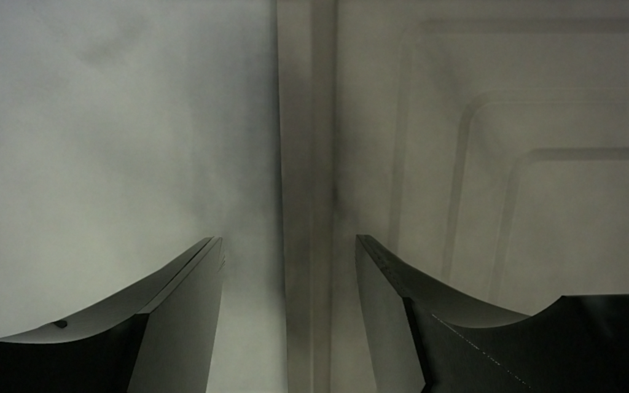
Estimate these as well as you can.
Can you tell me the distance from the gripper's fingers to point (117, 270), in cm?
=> 7.6 centimeters.
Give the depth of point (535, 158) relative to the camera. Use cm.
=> 15.4 centimeters.
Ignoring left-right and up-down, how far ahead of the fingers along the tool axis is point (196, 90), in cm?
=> 4.0 centimeters.
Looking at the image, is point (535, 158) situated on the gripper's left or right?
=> Right.
